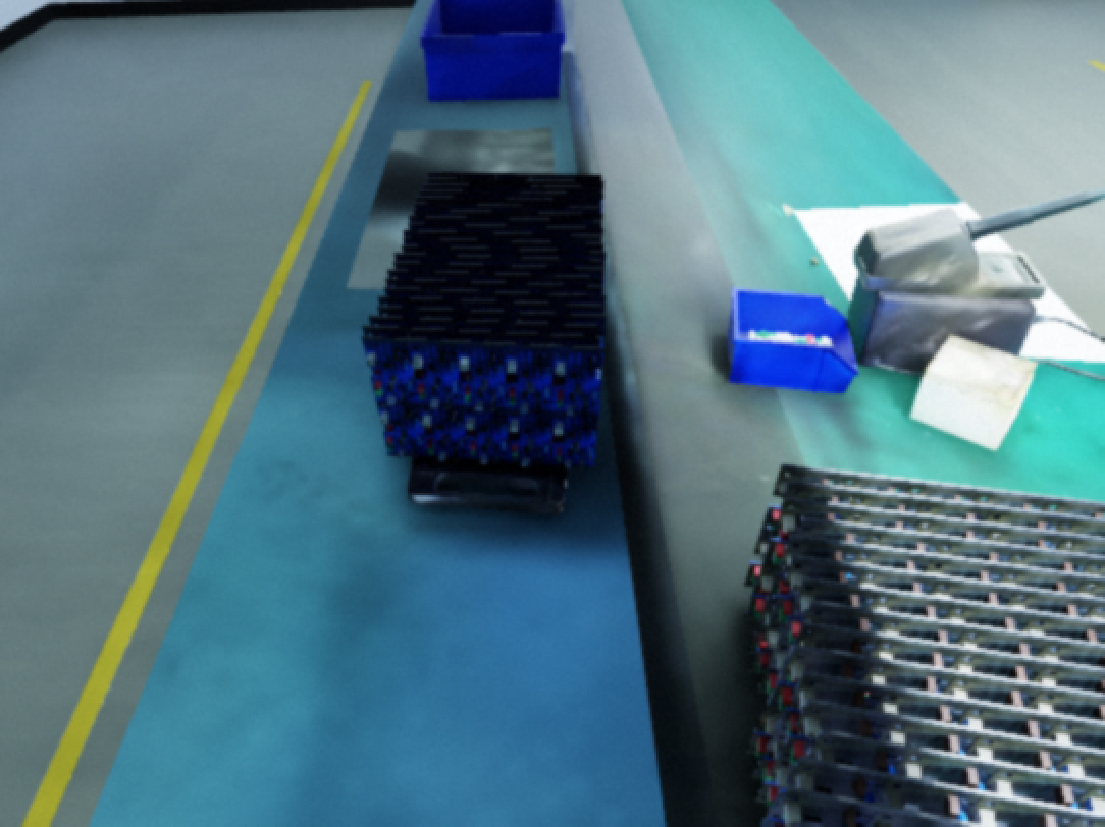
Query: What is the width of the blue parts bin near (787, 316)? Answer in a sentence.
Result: The width across the blue parts bin near (787, 316) works out to 0.13 m.
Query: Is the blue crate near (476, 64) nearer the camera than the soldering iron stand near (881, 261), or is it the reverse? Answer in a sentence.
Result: Comparing the blue crate near (476, 64) with the soldering iron stand near (881, 261), the nearer to the camera is the soldering iron stand.
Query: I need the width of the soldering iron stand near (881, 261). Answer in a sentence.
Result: The true width of the soldering iron stand near (881, 261) is 0.09 m.
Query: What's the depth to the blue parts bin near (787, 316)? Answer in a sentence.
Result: The camera sees the blue parts bin near (787, 316) at a depth of 0.98 m.
